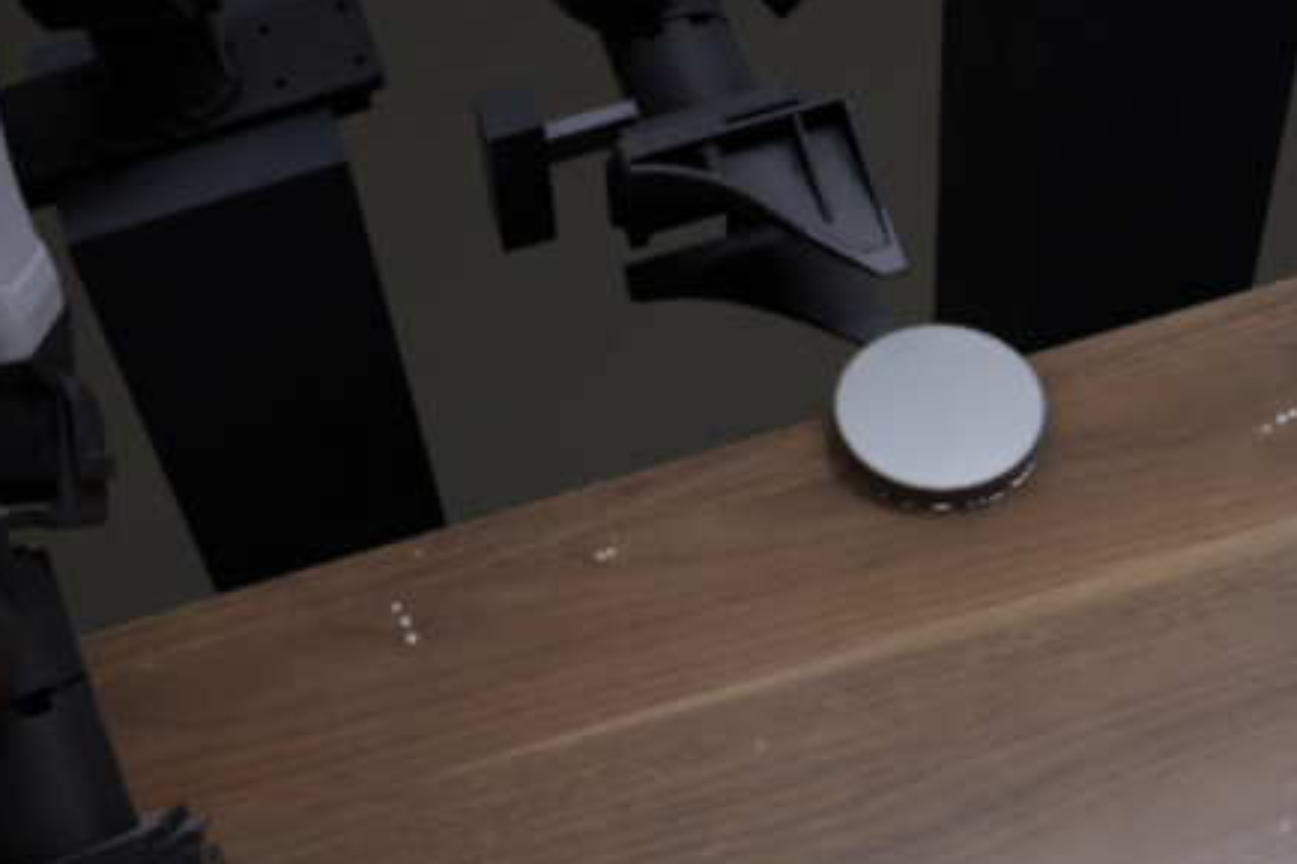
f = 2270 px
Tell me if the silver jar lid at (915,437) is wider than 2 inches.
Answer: Yep
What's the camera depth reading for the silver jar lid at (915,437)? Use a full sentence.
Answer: The silver jar lid at (915,437) sits 35.9 inches from the camera.
